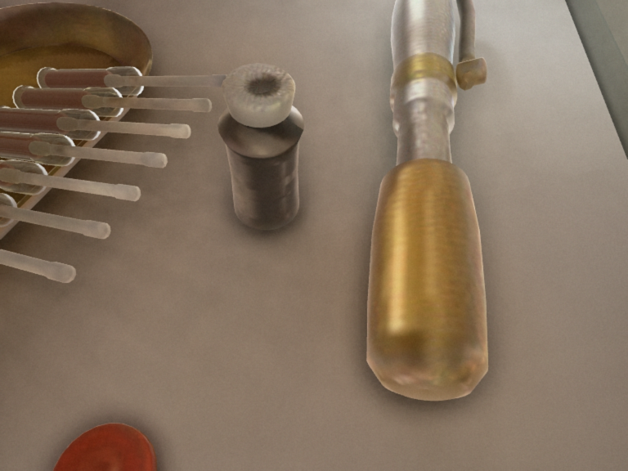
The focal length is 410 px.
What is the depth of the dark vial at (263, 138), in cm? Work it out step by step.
Real size ≈ 4.8 cm
Edges: (248, 63), (281, 226)
Size in the image = √((281 - 248)² + (226 - 63)²) = 166 px
Distance = focal length × real size / size in the image = 410 × 4.8 / 166 = 11.9 cm
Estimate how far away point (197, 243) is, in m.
0.128
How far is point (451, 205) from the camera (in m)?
0.104
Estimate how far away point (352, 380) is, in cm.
10.7
